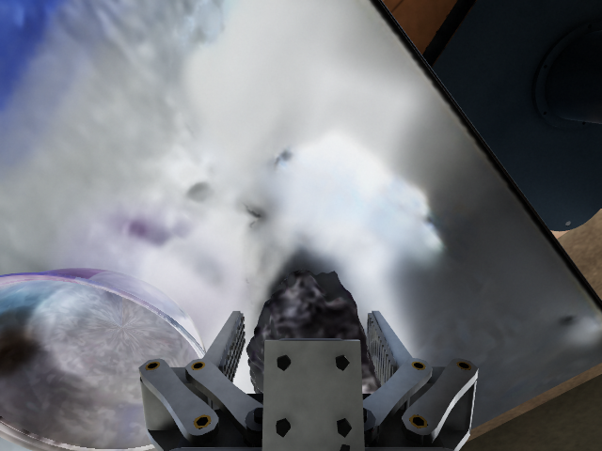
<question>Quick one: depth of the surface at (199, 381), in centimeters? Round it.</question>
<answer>13 centimeters.</answer>
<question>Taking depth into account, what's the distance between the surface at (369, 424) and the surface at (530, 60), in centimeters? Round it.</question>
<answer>75 centimeters.</answer>
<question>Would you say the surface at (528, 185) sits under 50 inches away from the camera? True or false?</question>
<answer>True.</answer>
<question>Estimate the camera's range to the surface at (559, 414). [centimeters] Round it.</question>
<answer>142 centimeters.</answer>
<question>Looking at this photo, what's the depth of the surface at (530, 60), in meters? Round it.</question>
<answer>0.60 meters.</answer>
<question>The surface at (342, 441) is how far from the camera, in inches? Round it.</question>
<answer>3 inches.</answer>
